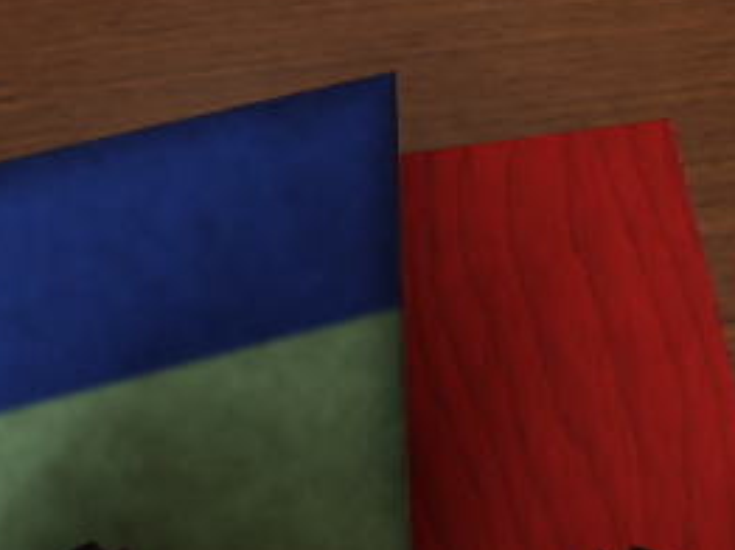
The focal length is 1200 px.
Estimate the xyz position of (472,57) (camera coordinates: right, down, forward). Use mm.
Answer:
(22, -45, 247)

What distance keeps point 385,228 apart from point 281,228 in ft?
0.040

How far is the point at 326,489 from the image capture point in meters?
0.132

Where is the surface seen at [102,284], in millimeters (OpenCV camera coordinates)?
(-29, 1, 132)

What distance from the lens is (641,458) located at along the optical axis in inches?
5.63

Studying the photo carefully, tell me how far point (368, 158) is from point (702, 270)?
0.044 metres

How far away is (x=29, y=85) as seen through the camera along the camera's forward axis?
23.0 cm

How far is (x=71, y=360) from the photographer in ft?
0.425

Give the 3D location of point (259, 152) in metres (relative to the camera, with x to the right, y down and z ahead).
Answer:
(-0.013, -0.014, 0.138)

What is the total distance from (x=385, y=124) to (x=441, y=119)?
103 millimetres

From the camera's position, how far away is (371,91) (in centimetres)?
14.2

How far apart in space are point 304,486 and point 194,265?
0.027 m

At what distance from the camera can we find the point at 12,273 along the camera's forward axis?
0.427 feet

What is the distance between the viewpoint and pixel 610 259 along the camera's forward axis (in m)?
0.147

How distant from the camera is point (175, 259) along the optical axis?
13.4cm

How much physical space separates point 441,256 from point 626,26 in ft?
0.423

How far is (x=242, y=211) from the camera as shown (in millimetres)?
136
